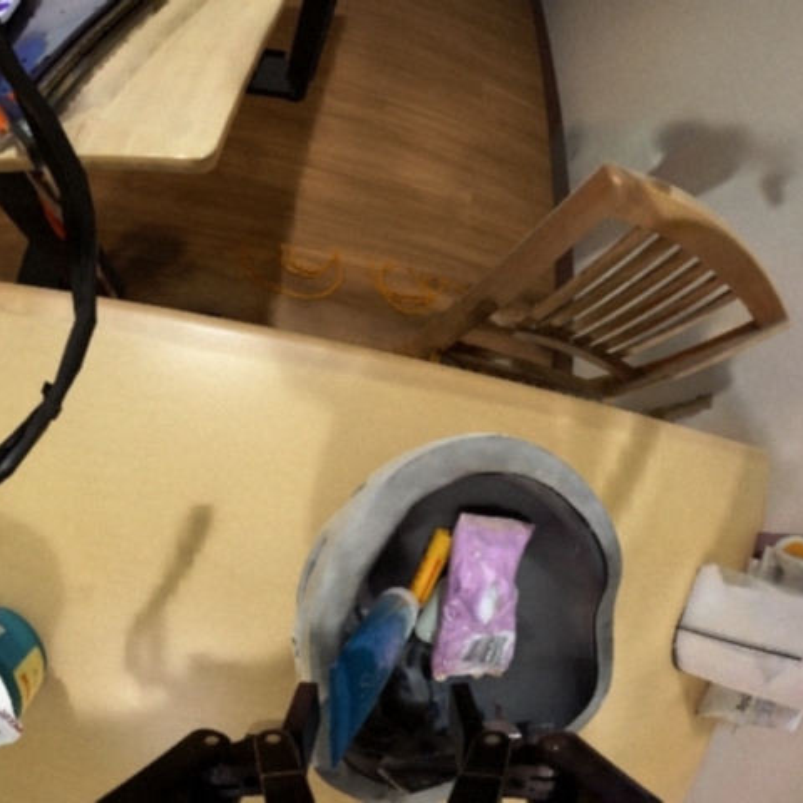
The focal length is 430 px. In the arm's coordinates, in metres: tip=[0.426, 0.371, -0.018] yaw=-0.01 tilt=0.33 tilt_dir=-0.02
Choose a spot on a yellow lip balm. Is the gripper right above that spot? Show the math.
Yellow lip balm: pixel (430, 567)
Where the gripper would land: (371, 681)
Error right in the image ~ 0.069 m
Error up in the image ~ 0.025 m
Image right, in the arm's axes = (cos(yaw), sin(yaw)) = (cos(-0.01), sin(-0.01)) = (1.000, -0.010)
Image up, in the arm's axes = (-sin(yaw), cos(yaw)) = (0.010, 1.000)
Move = error right * image right + error up * image up = 0.069 * (1.000, -0.010) + 0.025 * (0.010, 1.000) = (0.069, 0.024) m
New position = tip + move = (0.426, 0.371) + (0.069, 0.024) = (0.495, 0.395) m
Length of the move = sqrt(0.069**2 + 0.024**2) = 0.073 m
Lined up (within 0.02 m)? 0.073 >= 0.02, so no
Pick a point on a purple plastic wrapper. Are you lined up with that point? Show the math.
Purple plastic wrapper: pixel (484, 594)
Where the gripper would land: (371, 681)
Error right in the image ~ 0.087 m
Error up in the image ~ 0.015 m
Image right, in the arm's axes = (cos(yaw), sin(yaw)) = (cos(-0.01), sin(-0.01)) = (1.000, -0.010)
Image up, in the arm's axes = (-sin(yaw), cos(yaw)) = (0.010, 1.000)
Move = error right * image right + error up * image up = 0.087 * (1.000, -0.010) + 0.015 * (0.010, 1.000) = (0.087, 0.014) m
New position = tip + move = (0.426, 0.371) + (0.087, 0.014) = (0.513, 0.385) m
Length of the move = sqrt(0.087**2 + 0.014**2) = 0.088 m
Lined up (within 0.02 m)? 0.088 >= 0.02, so no
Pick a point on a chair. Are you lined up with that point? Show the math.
Chair: pixel (567, 225)
Where the gripper would land: (371, 681)
Error right in the image ~ 0.248 m
Error up in the image ~ 0.331 m
Image right, in the arm's axes = (cos(yaw), sin(yaw)) = (cos(-0.01), sin(-0.01)) = (1.000, -0.010)
Image up, in the arm's axes = (-sin(yaw), cos(yaw)) = (0.010, 1.000)
Move = error right * image right + error up * image up = 0.248 * (1.000, -0.010) + 0.331 * (0.010, 1.000) = (0.251, 0.329) m
New position = tip + move = (0.426, 0.371) + (0.251, 0.329) = (0.677, 0.700) m
Length of the move = sqrt(0.251**2 + 0.329**2) = 0.414 m
Lined up (within 0.02 m)? 0.414 >= 0.02, so no
